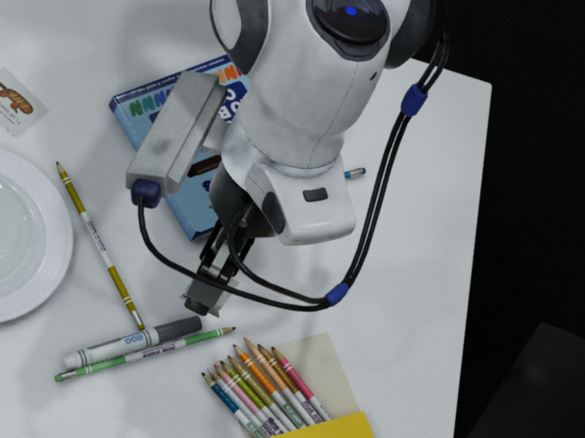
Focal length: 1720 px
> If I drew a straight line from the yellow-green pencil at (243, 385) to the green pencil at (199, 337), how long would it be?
0.06 m
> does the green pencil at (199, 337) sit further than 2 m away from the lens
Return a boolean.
false
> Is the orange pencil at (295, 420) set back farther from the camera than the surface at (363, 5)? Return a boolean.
true
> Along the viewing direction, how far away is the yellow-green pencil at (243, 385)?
1.59 m
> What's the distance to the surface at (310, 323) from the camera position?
1.65 m
